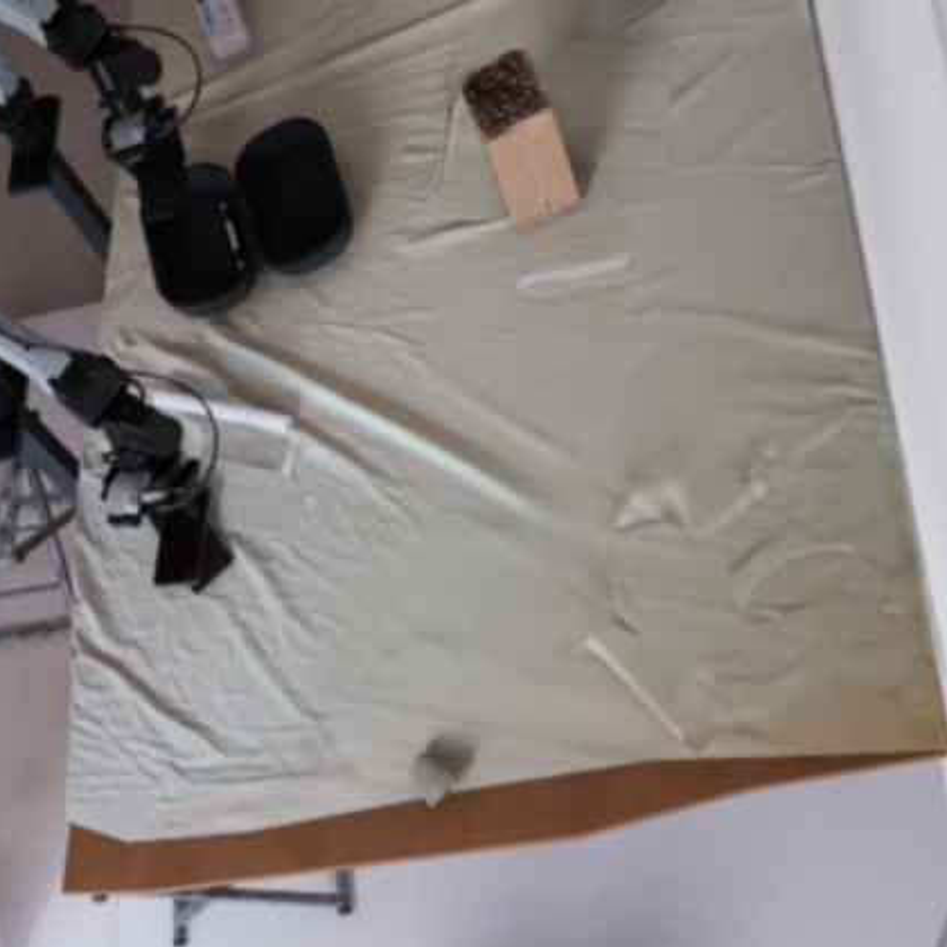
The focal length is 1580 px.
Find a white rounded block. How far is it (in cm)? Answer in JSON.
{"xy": [215, 14], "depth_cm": 280.3}
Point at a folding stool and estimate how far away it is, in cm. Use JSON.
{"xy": [201, 903], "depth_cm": 253.0}
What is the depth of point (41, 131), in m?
2.792
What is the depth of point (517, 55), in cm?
230.6
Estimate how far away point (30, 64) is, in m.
3.776
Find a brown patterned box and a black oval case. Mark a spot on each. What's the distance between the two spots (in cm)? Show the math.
Brown patterned box: pixel (524, 163), depth ≈ 231.0 cm
Black oval case: pixel (303, 215), depth ≈ 255.4 cm
Offset across the image ≈ 34.1 cm
Depth offset = 255.4 − 231.0 = 24.4 cm
Total distance = √(offset across the image² + depth offset²) = √(34.1² + 24.4²) = 41.9 cm
